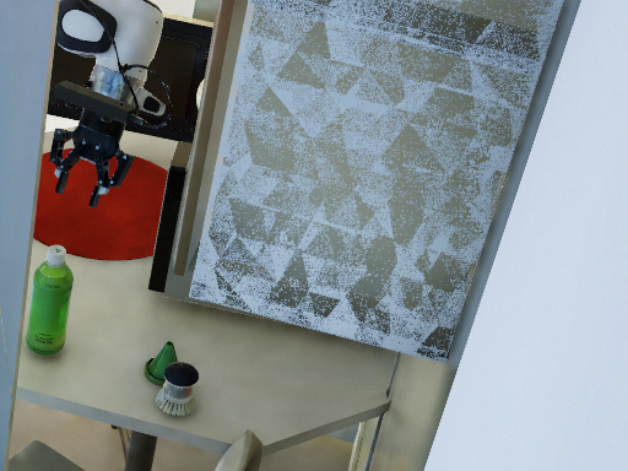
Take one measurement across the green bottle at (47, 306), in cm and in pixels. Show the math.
Real size ≈ 6.3 cm
Opposite edges: (30, 304), (68, 309)
Apparent size = √((68 - 30)² + (309 - 304)²) = 38 px
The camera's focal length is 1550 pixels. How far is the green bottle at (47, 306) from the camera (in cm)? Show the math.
Depth = focal length × real size / apparent size = 1550 × 6.3 / 38 = 257.0 cm
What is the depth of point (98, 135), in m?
2.579
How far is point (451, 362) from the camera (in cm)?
168.4
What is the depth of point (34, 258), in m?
2.859
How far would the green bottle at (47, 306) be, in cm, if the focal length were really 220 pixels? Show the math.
Depth = focal length × real size / apparent size = 220 × 6.3 / 38 = 36.5 cm
